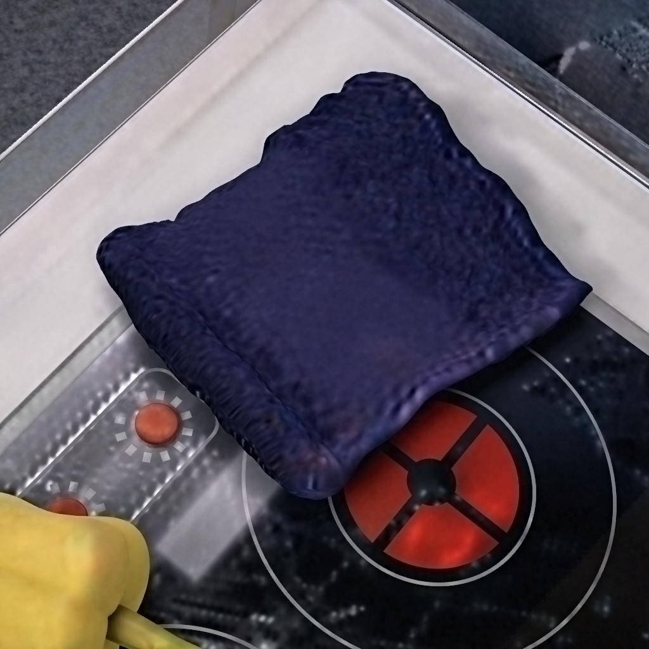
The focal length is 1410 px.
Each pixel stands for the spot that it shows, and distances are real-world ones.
Measured point to point, point (x=376, y=480) and point (x=191, y=77) are 15.0 cm apart.
As the crow flies, point (x=68, y=256) to the purple cloth @ (x=282, y=263) is 6.9 cm.
Comparing point (x=9, y=77) and point (x=191, y=77), the smaller distance from the camera belongs to point (x=191, y=77).
